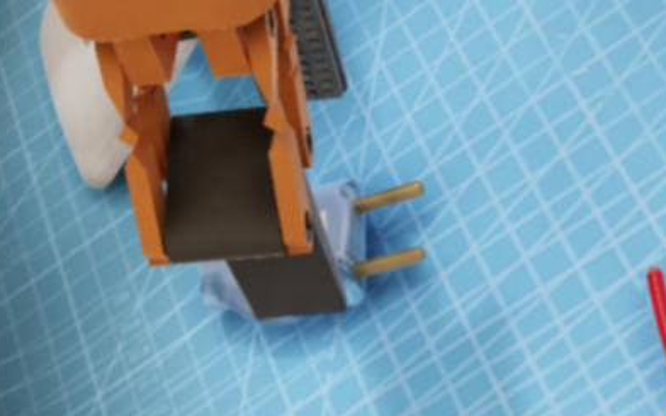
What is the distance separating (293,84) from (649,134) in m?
0.127

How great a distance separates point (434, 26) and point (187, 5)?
19.3 cm

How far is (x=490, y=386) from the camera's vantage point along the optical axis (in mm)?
422

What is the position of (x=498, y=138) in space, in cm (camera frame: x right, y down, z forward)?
(4.2, -1.8, 45.6)

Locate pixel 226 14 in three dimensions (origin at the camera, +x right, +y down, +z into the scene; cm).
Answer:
(-1.8, -3.2, 30.2)

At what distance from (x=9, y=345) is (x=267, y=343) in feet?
0.298

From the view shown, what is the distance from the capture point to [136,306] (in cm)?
49.3

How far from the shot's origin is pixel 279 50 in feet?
1.096

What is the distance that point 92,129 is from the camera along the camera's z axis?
515mm

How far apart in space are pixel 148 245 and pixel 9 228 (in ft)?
0.685

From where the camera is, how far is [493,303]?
43.3 cm

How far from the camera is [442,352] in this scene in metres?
0.434

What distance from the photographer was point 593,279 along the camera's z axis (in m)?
0.421

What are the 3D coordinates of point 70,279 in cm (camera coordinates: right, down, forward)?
(-7.5, 2.0, 51.2)

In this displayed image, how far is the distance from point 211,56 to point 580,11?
0.559ft

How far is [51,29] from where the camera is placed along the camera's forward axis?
549mm

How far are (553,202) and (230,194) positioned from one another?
123mm

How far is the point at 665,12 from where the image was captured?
448 millimetres
